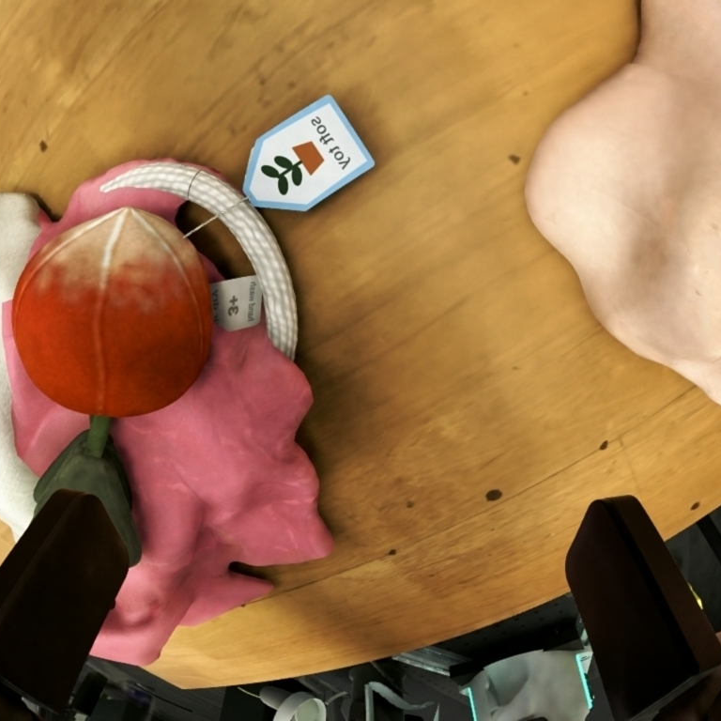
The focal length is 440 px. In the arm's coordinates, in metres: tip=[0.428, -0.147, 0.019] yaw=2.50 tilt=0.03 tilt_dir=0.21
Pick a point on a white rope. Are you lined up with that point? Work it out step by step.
White rope: at (241, 219)
Spot straight below the gripper: (362, 289)
Gap right in the picture ≈ -0.046 m
Gap up in the picture ≈ 0.033 m
Picture right, in the arm's axes = (cos(yaw), sin(yaw)) = (cos(2.50), sin(2.50)) = (-0.801, 0.598)
Picture up, in the arm's axes = (-sin(yaw), cos(yaw)) = (-0.598, -0.801)
Move = gap right · picture right + gap up · picture up = -0.046 · (-0.801, 0.598) + 0.033 · (-0.598, -0.801) = (0.017, -0.054) m
New position = tip + move = (0.428, -0.147) + (0.017, -0.054) = (0.445, -0.201) m
Distance to move = √(0.017² + (-0.054)²) = 0.057 m
Lined up (within 0.02 m)? 0.057 ≥ 0.02, so no
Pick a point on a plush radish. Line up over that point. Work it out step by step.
Plush radish: at (133, 324)
Spot straight below the gripper: (362, 289)
Gap right in the picture ≈ -0.071 m
Gap up in the picture ≈ 0.011 m, ignoring height (the point only appears below the landing spot because of the viewpoint)
Picture right, in the arm's axes = (cos(yaw), sin(yaw)) = (cos(2.50), sin(2.50)) = (-0.801, 0.598)
Picture up, in the arm's axes = (-sin(yaw), cos(yaw)) = (-0.598, -0.801)
Move = gap right · picture right + gap up · picture up = -0.071 · (-0.801, 0.598) + 0.011 · (-0.598, -0.801) = (0.050, -0.051) m
New position = tip + move = (0.428, -0.147) + (0.050, -0.051) = (0.478, -0.198) m
Distance to move = √(0.050² + (-0.051)²) = 0.071 m
Already lined up (within 0.02 m)? 0.071 ≥ 0.02, so no
